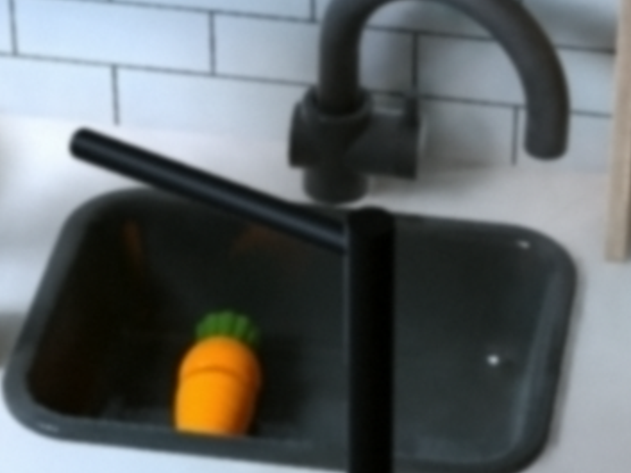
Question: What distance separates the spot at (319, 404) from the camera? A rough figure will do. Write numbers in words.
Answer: one hundred fifty centimetres

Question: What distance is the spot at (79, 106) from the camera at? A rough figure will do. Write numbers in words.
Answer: one hundred fifty-seven centimetres

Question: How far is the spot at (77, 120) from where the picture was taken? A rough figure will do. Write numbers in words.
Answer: one hundred fifty-eight centimetres

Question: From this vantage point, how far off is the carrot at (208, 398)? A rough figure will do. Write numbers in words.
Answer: one hundred forty-five centimetres

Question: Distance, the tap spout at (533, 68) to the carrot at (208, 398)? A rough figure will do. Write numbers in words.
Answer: twenty-one centimetres

